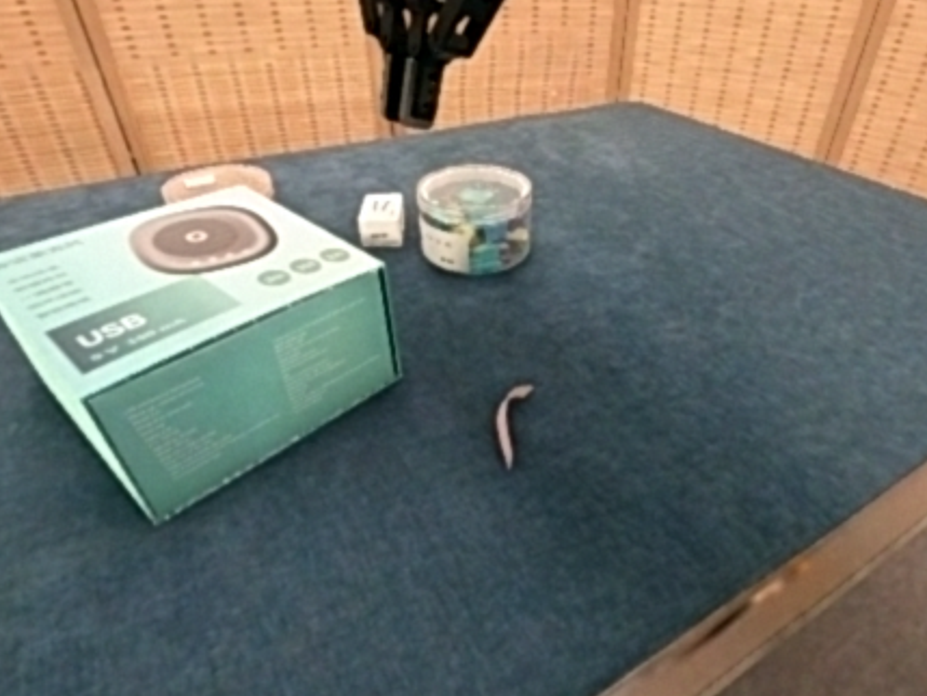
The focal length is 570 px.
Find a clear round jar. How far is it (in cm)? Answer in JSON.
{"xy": [439, 243], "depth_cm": 50.5}
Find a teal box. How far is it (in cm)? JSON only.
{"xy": [106, 323], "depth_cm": 29.0}
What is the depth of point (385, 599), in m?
0.275
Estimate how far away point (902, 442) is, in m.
0.367
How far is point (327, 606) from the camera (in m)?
0.271
